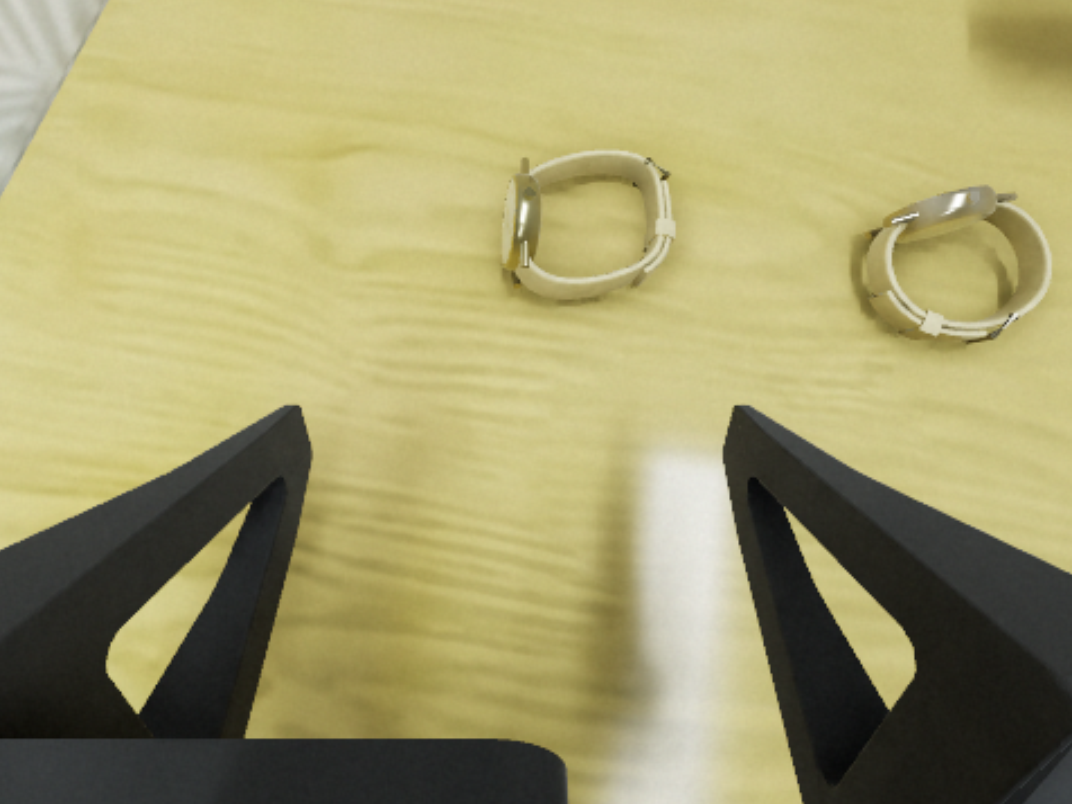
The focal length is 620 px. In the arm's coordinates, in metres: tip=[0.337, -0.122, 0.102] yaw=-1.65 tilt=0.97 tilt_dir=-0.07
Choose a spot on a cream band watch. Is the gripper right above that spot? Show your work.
Cream band watch: pixel (530, 212)
Spot straight below the gripper: (523, 482)
Error right in the image ≈ 0.003 m
Error up in the image ≈ 0.078 m
Image right, in the arm's axes = (cos(yaw), sin(yaw)) = (cos(-1.65), sin(-1.65)) = (-0.079, -0.997)
Image up, in the arm's axes = (-sin(yaw), cos(yaw)) = (0.997, -0.079)
Move = error right × image right + error up × image up = 0.003 × (-0.079, -0.997) + 0.078 × (0.997, -0.079) = (0.078, -0.009) m
Target = tip + move = (0.337, -0.122) + (0.078, -0.009) = (0.415, -0.131) m
Length of the move = √(0.078² + (-0.009)²) = 0.079 m
Lined up (within 0.02 m)? 0.079 ≥ 0.02, so no
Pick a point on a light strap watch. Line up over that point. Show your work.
Light strap watch: pixel (906, 224)
Spot straight below the gripper: (523, 482)
Error right in the image ≈ 0.124 m
Error up in the image ≈ 0.080 m
Image right, in the arm's axes = (cos(yaw), sin(yaw)) = (cos(-1.65), sin(-1.65)) = (-0.079, -0.997)
Image up, in the arm's axes = (-sin(yaw), cos(yaw)) = (0.997, -0.079)
Move = error right × image right + error up × image up = 0.124 × (-0.079, -0.997) + 0.080 × (0.997, -0.079) = (0.070, -0.130) m
Target = tip + move = (0.337, -0.122) + (0.070, -0.130) = (0.407, -0.252) m
Length of the move = √(0.070² + (-0.130)²) = 0.148 m
Lined up to begin with (within 0.02 m)? 0.148 ≥ 0.02, so no
